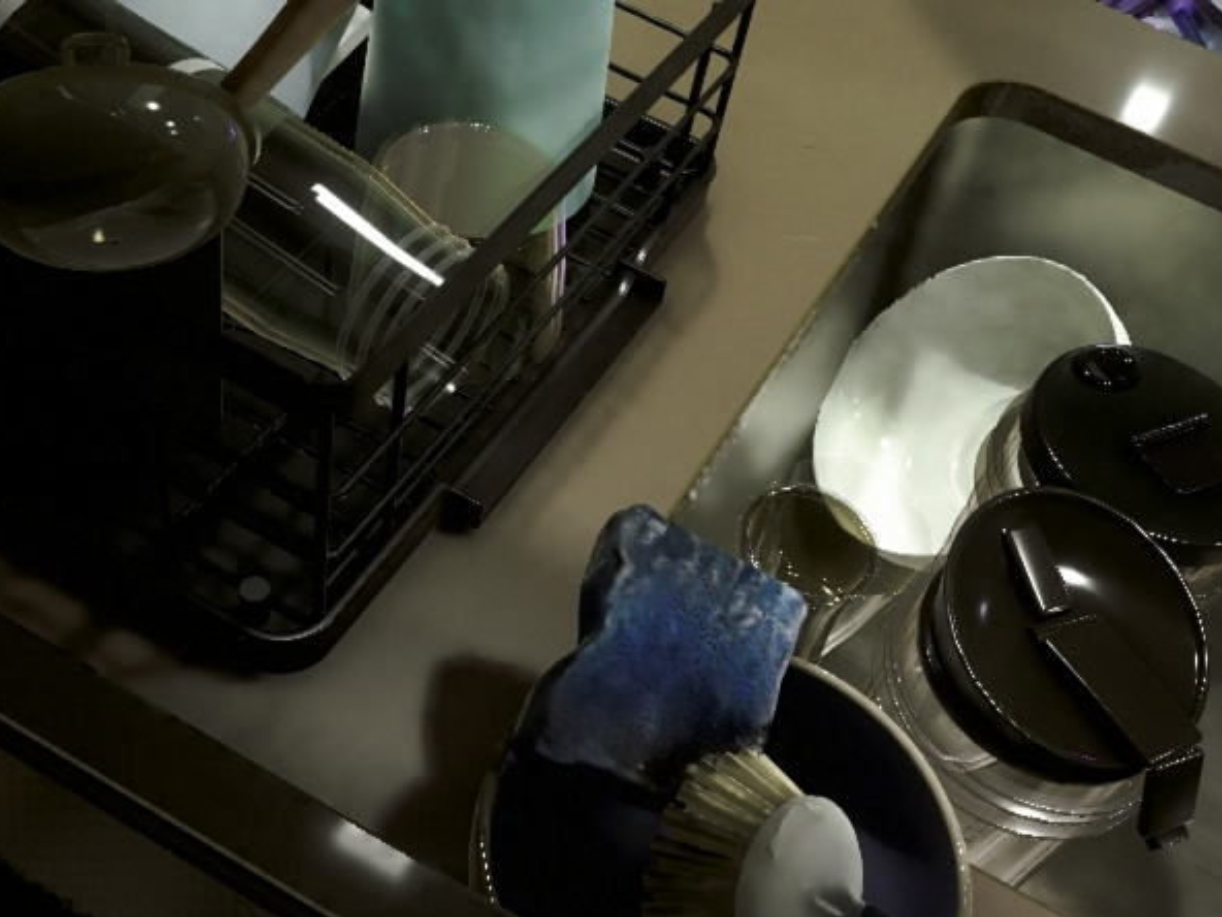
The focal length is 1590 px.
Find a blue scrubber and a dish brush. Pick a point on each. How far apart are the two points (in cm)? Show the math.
Blue scrubber: pixel (671, 688), depth ≈ 41.6 cm
Dish brush: pixel (725, 858), depth ≈ 38.5 cm
Offset in the image plane ≈ 3.9 cm
Depth offset = 41.6 − 38.5 = 3.1 cm
Straight-line distance = √(offset in the image plane² + depth offset²) = √(3.9² + 3.1²) = 5.0 cm
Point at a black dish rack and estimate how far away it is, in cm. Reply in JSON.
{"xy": [368, 490], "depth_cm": 51.2}
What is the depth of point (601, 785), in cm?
40.5
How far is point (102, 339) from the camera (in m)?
0.421
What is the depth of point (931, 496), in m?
0.795
